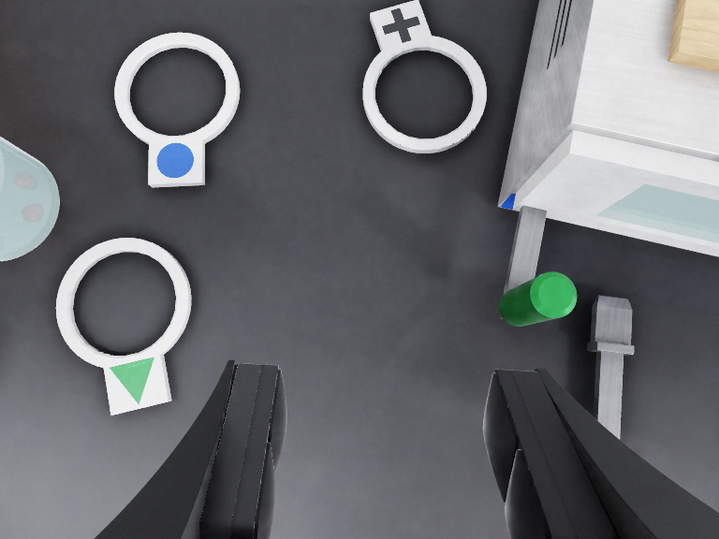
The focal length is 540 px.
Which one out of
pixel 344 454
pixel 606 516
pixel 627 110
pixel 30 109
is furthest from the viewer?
pixel 30 109

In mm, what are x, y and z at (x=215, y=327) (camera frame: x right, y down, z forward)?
(-67, 27, 253)

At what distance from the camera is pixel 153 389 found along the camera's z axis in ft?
0.797

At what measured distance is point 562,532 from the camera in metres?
0.086

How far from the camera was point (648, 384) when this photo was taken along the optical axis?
0.248 m

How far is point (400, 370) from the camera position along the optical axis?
250mm

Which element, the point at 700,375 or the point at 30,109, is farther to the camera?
the point at 30,109

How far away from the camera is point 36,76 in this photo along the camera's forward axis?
0.275 metres

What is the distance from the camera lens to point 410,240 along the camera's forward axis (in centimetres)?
26.0

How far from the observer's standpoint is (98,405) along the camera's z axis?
0.811ft

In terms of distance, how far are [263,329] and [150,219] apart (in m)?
0.078

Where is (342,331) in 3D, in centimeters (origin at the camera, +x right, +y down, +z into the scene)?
(-0.8, 2.9, 25.3)

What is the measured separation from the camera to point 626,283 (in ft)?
0.840

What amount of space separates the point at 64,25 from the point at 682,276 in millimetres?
332

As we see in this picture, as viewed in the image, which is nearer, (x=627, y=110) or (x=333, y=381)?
(x=627, y=110)

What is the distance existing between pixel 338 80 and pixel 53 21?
15.1 centimetres

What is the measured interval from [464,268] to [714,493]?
0.148m
